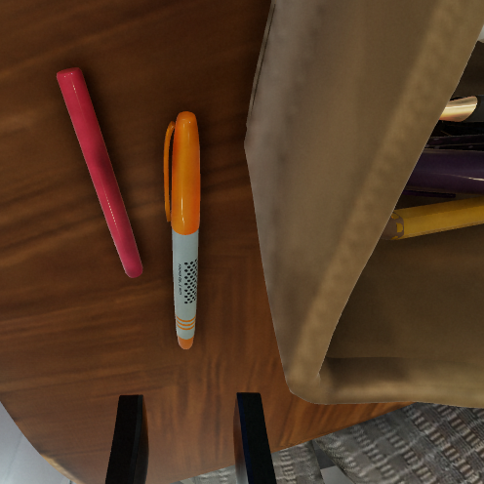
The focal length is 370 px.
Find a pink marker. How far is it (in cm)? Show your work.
Position in the image: (111, 196)
Endpoints: (67, 68), (136, 276)
Size in the image = sqrt((136 - 67)^2 + (276 - 68)^2) = 219 px
Physical size: about 9.5 cm
Depth = focal length * physical size / size in the image = 370 * 9.5 / 219 = 16.1 cm
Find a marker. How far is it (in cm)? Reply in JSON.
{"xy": [183, 283], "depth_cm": 17.9}
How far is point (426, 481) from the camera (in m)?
0.896
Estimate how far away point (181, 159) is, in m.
0.140
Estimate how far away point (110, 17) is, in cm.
12.2
